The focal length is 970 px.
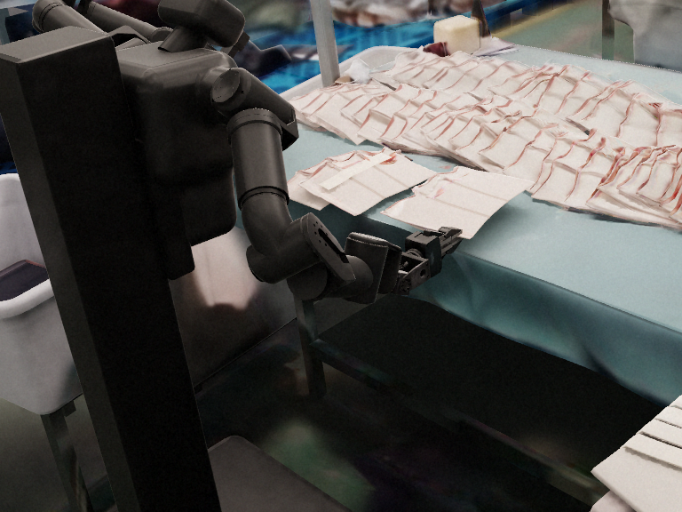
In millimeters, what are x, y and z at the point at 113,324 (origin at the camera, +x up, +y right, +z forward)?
(-129, -426, 1813)

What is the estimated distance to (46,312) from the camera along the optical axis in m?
2.281

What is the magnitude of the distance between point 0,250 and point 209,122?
4.630 ft

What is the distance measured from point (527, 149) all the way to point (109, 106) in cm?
106.4

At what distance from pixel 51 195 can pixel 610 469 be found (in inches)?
40.05

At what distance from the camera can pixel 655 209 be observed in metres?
2.052

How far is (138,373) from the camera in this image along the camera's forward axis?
1.886 metres

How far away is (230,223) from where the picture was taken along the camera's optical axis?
1.910 meters

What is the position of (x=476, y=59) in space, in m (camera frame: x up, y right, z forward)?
(0.616, 0.424, 3.016)

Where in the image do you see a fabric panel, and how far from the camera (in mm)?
(474, 199), 2095 mm

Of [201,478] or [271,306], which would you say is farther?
[271,306]

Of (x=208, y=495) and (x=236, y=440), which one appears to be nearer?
(x=208, y=495)

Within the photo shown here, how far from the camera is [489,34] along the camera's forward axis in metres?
3.285

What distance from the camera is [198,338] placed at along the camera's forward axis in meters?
3.003

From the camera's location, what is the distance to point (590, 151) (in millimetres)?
2275

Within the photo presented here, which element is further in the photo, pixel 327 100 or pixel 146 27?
pixel 327 100

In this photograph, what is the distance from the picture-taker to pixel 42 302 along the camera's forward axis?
7.421 ft

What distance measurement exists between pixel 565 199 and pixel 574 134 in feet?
1.018
